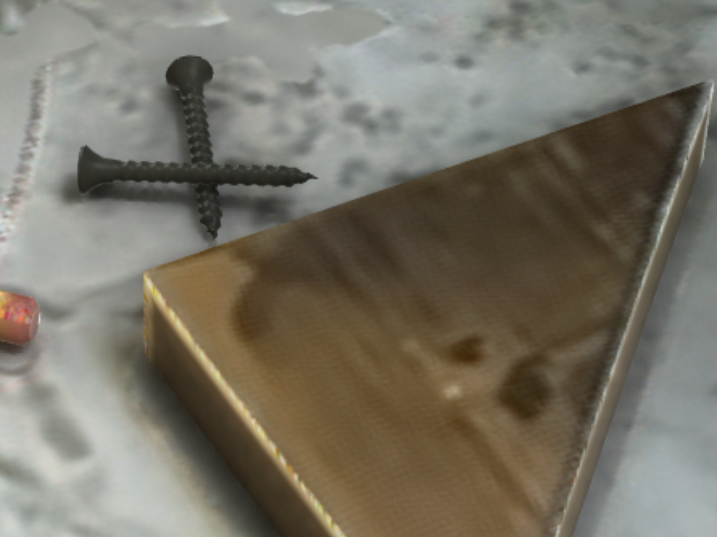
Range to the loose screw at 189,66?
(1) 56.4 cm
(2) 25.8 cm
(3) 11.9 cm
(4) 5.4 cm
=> (1)
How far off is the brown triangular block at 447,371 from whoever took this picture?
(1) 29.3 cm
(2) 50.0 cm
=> (2)
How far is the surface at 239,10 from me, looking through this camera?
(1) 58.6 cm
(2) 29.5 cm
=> (1)
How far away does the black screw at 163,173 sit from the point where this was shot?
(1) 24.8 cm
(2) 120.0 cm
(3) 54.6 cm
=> (3)
